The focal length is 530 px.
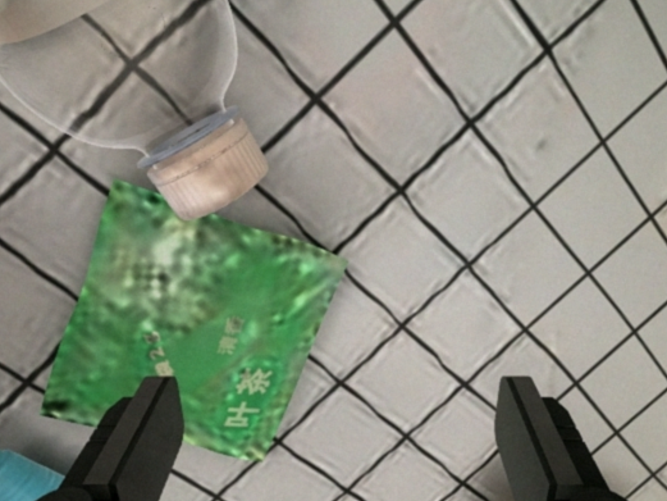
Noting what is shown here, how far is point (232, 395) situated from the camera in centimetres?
21.4

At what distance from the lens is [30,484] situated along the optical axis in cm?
19.6

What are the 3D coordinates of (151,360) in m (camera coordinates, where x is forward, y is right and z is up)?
(0.203, -0.068, -0.041)

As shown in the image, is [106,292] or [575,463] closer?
[575,463]

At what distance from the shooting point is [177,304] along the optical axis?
0.20 meters

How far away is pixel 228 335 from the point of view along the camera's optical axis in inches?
8.06

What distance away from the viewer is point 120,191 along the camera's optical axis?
183mm

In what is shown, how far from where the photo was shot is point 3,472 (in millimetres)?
193

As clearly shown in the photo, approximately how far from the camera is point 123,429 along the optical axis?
12.0cm

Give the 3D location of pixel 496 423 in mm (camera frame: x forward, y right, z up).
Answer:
(142, 44, -47)

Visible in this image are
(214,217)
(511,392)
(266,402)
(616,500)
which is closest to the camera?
(616,500)

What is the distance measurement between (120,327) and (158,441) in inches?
3.13

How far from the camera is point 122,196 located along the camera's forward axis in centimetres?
18.3

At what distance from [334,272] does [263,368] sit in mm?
48

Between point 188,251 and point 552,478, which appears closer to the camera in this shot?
point 552,478

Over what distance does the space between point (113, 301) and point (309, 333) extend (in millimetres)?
74

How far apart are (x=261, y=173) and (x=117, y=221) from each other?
0.204 ft

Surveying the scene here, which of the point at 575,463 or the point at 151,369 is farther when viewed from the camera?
the point at 151,369

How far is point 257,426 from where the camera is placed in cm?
22.4

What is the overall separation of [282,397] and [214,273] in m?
0.06

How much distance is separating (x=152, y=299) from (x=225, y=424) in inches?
2.50

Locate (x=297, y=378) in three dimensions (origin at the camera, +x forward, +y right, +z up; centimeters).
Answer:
(22.0, -1.5, -5.3)

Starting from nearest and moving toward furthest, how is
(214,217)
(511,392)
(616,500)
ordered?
(616,500)
(511,392)
(214,217)
